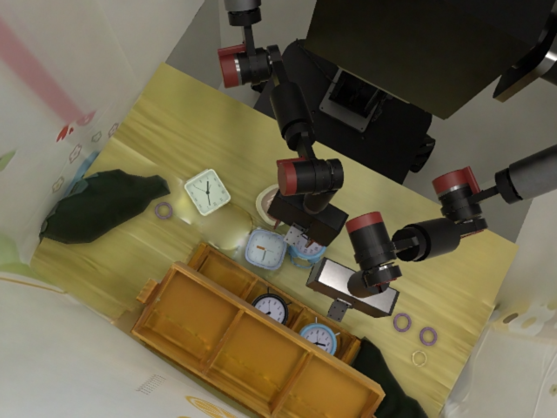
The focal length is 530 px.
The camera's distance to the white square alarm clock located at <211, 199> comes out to one hundred twenty-four centimetres.
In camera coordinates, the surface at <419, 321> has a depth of one hundred twenty-six centimetres.
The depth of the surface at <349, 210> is one hundred twenty-nine centimetres.
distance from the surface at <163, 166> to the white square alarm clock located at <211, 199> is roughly fourteen centimetres
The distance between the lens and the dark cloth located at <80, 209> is one hundred sixteen centimetres.
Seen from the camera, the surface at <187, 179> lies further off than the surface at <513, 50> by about fifty-six centimetres.
